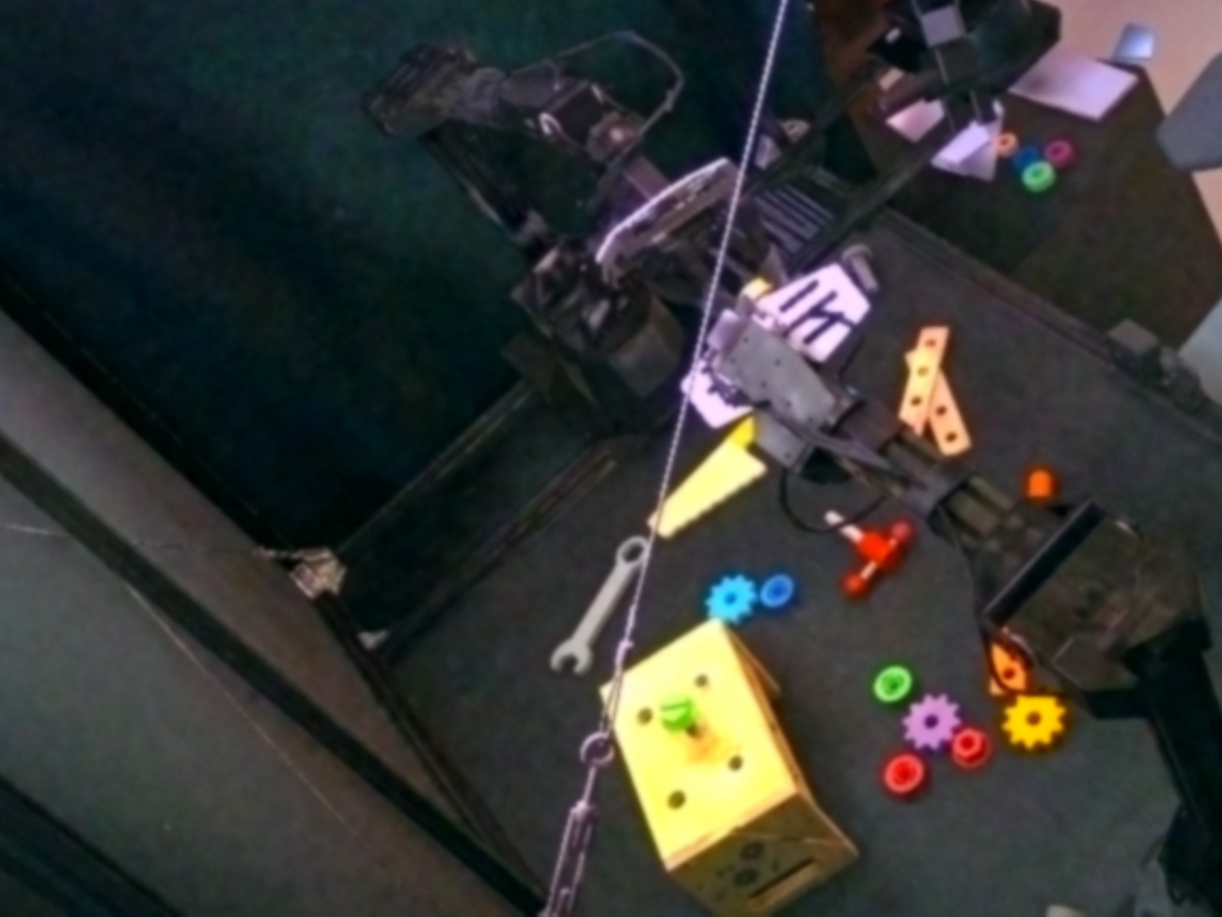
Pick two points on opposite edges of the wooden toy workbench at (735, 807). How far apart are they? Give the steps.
Real size ≈ 23.8 cm
Edge pixels: (660, 650), (783, 906)
Size in pixels = sqrt((783 - 660)^2 + (906 - 650)^2) = 284 px
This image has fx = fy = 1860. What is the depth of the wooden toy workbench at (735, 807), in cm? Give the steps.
Depth = focal length * real size / size in pixels = 1860 * 23.8 / 284 = 155.9 cm
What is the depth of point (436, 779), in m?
1.870
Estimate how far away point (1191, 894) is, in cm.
123.2
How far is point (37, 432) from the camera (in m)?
1.496
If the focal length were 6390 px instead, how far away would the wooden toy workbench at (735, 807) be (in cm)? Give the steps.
Depth = focal length * real size / size in pixels = 6390 * 23.8 / 284 = 535.5 cm
